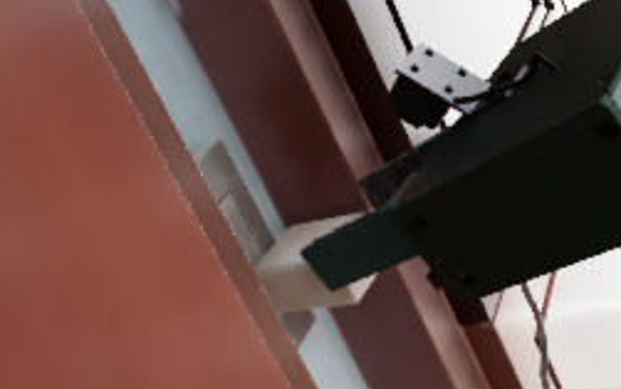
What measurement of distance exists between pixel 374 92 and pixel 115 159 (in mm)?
208

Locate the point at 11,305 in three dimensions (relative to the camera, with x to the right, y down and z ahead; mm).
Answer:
(-85, 31, 229)

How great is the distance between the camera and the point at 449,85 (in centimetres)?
33.8

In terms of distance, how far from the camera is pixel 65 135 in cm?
26.0

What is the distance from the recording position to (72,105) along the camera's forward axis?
26.5 centimetres

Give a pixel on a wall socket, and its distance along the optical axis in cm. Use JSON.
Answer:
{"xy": [221, 169], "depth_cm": 42.6}

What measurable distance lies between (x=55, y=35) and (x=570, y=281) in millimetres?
531

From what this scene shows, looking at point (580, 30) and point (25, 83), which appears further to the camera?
point (580, 30)

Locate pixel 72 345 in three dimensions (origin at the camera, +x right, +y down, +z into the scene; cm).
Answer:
(-7.1, 4.5, 24.5)

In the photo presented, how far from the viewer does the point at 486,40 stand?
65.0 centimetres

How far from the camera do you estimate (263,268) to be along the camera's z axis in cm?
42.5

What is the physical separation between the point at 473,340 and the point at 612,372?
11.04 inches

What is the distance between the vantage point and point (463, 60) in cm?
59.8

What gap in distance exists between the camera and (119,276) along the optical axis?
26.7 cm

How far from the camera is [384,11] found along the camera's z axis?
47.1cm

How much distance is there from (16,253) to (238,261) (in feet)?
0.375

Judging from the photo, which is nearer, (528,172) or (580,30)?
(528,172)
